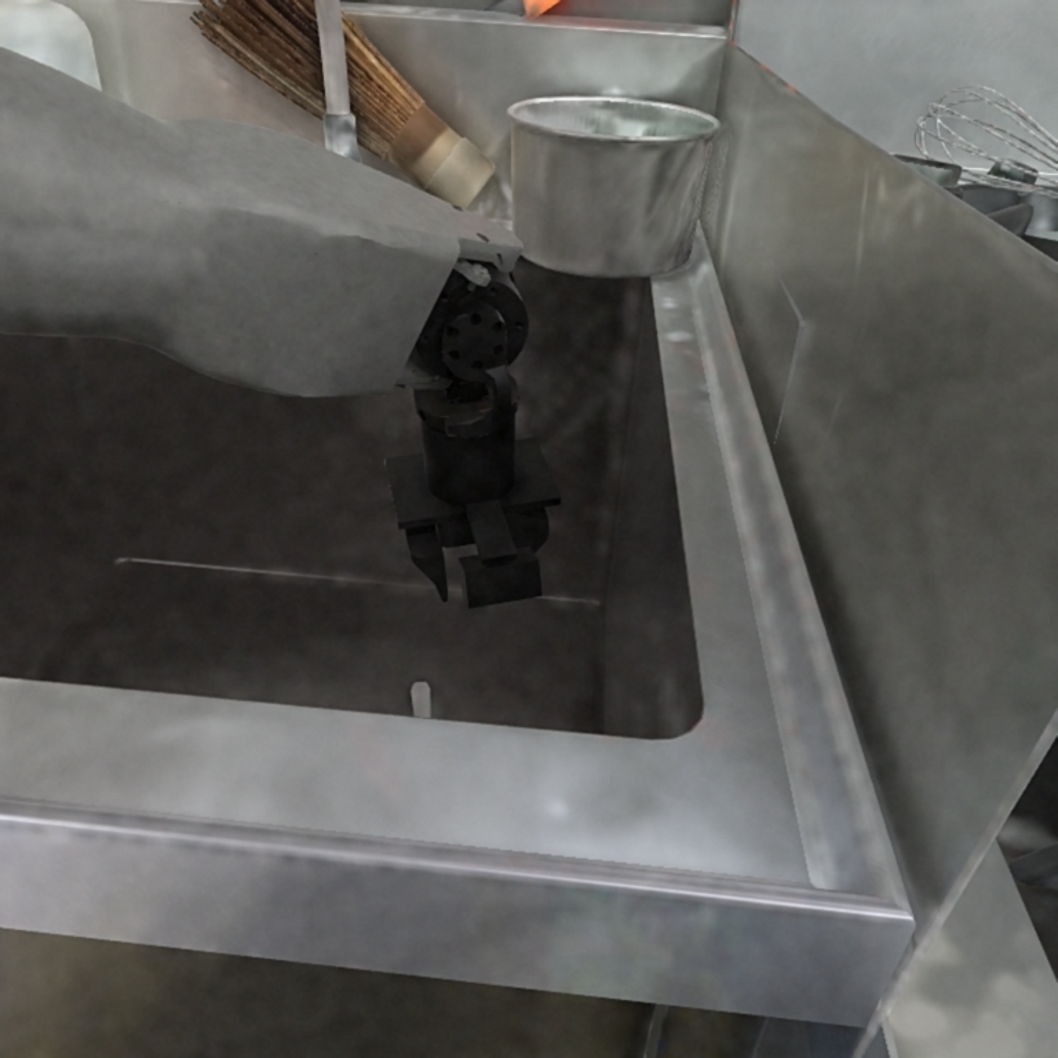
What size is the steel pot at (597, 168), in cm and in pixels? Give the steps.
Actual size: about 14.4 cm
Edge pixels: (511, 187), (703, 187)
Size in the image = 703 - 511 = 192 px
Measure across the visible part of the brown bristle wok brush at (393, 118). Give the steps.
Actual size: about 6.2 cm
Edge pixels: (364, 148), (418, 94)
Size in the image = sqrt((418 - 364)^2 + (148 - 94)^2) = 76 px
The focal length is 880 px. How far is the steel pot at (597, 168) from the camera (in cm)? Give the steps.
Distance from the camera = focal length * actual size / size in the image = 880 * 14.4 / 192 = 66.0 cm
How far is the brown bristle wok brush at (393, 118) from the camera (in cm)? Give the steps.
Distance from the camera = focal length * actual size / size in the image = 880 * 6.2 / 76 = 71.8 cm
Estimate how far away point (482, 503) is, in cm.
52.0
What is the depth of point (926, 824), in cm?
22.4
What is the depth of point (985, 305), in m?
0.225
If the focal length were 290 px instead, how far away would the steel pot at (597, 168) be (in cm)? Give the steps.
Distance from the camera = focal length * actual size / size in the image = 290 * 14.4 / 192 = 21.8 cm
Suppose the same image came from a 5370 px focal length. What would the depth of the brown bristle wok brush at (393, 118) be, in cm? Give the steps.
Distance from the camera = focal length * actual size / size in the image = 5370 * 6.2 / 76 = 438.1 cm
